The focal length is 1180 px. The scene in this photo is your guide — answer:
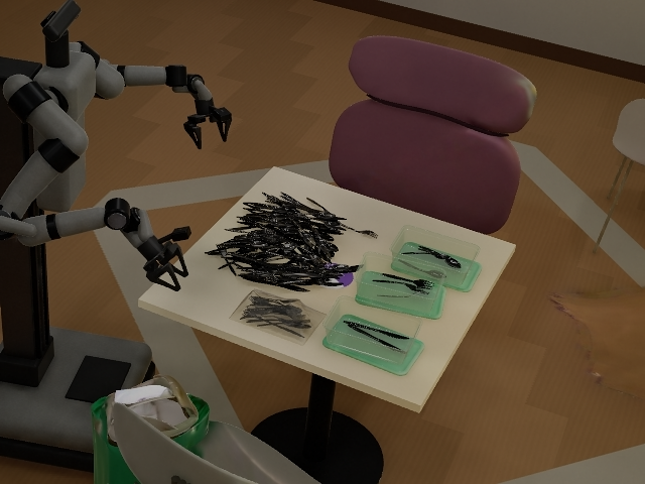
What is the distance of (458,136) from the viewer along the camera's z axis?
389.6cm

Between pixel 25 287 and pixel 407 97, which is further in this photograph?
pixel 407 97

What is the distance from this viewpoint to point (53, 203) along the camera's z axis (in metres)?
3.17

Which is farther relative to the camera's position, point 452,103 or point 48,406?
point 452,103

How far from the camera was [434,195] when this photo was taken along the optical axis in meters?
3.97

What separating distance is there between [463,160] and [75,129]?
57.73 inches

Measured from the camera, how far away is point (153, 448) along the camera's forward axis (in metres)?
2.33

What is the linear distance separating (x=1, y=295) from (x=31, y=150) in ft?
1.74

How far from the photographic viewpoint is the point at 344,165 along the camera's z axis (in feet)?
13.19

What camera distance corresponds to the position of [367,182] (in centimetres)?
402.8

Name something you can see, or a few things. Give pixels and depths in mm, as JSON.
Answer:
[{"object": "purple chair", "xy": [376, 151], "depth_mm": 3987}, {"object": "clear tray", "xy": [410, 244], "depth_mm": 3411}]

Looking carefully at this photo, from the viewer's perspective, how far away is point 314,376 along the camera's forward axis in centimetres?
348.5

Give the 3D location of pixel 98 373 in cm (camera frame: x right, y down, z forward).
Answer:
(-69.2, 40.6, 363.9)

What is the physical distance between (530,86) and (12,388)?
1836mm

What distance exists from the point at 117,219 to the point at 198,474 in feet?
2.81

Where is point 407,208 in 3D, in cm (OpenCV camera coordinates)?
(29.1, -11.5, 402.3)

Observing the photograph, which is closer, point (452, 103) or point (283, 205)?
point (283, 205)

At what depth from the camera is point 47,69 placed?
2991mm
